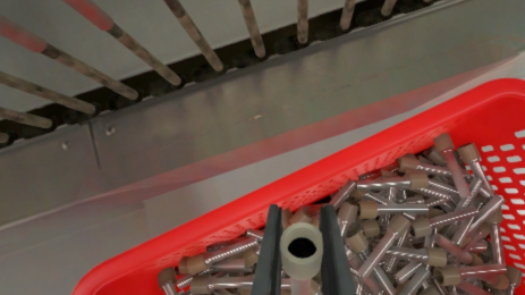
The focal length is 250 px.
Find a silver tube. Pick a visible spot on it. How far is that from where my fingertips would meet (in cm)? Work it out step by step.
Where the fingertips would meet: pixel (301, 225), depth ≈ 14.1 cm
Silver tube: pixel (294, 246), depth ≈ 13.0 cm
Forward = object depth - fingertip depth = 13.0 - 14.1 = -1.1 cm
Right of the fingertips ≈ -0.4 cm
Down from the fingertips ≈ 0.8 cm
Straight-line distance = √(forward² + right² + down²) = √((-1.1)² + (-0.4)² + 0.8²) = 1.4 cm
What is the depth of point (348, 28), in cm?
29.4
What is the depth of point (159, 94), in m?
0.292
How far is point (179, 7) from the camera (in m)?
0.191
